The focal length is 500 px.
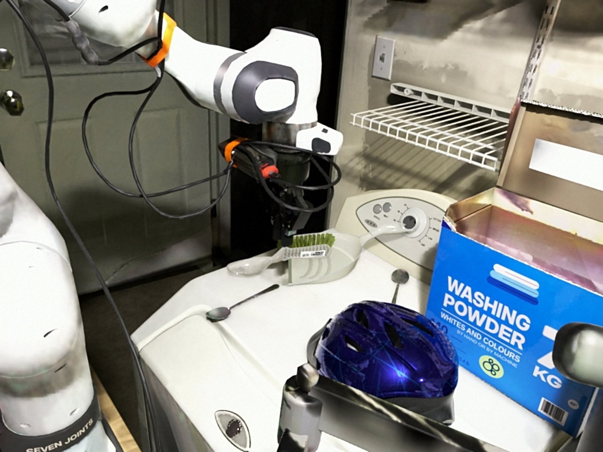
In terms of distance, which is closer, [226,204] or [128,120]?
[128,120]

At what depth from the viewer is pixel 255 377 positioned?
2.873 ft

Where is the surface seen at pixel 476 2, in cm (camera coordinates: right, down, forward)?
(42.2, -53.7, 120.1)

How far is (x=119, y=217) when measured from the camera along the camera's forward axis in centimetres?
215.9

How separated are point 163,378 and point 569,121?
823 mm

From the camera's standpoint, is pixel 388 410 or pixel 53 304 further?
pixel 53 304

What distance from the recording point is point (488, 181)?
1307 millimetres

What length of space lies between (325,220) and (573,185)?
1084 mm

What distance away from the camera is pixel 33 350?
19.03 inches

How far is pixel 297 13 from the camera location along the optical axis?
2.364m

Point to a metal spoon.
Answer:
(214,315)

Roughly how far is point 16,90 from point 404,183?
1.372 metres

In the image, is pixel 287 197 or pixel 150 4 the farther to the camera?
pixel 287 197

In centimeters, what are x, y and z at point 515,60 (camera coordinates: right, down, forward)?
(50.2, -38.9, 117.1)

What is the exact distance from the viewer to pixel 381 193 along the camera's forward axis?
1217 mm

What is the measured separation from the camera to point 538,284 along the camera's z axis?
72.1 cm

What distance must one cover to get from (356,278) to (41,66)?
1389mm

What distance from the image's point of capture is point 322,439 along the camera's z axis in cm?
76.3
